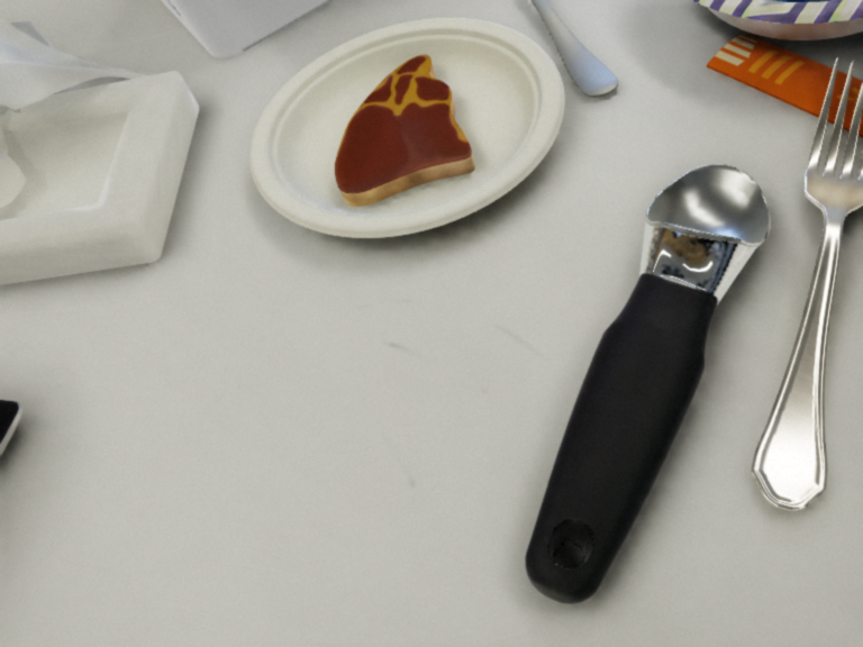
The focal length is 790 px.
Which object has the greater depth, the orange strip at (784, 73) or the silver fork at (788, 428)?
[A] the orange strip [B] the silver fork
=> [A] the orange strip
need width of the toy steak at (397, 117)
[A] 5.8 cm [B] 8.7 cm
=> [A] 5.8 cm
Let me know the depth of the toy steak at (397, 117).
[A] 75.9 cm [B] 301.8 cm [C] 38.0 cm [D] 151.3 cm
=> [C] 38.0 cm
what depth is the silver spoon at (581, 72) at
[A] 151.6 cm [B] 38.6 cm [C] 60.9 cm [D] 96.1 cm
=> [B] 38.6 cm
